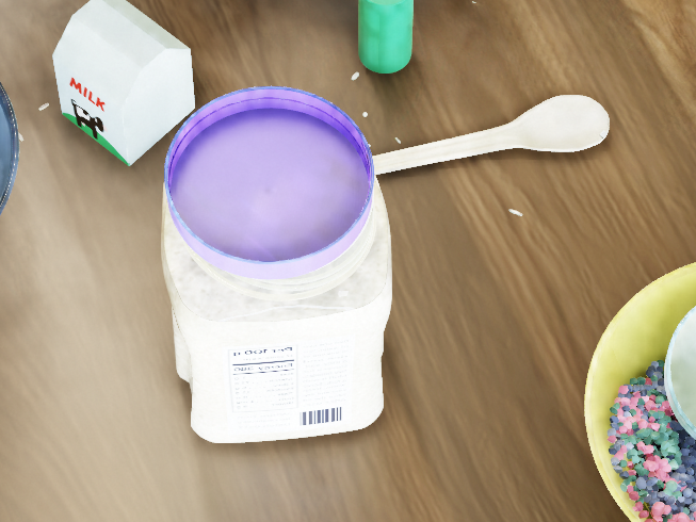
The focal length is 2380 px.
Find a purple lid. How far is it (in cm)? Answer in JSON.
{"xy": [279, 144], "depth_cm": 107.4}
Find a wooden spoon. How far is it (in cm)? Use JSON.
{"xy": [536, 124], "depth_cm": 126.5}
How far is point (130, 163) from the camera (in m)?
1.248
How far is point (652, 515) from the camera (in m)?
1.112
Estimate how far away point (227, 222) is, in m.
1.052
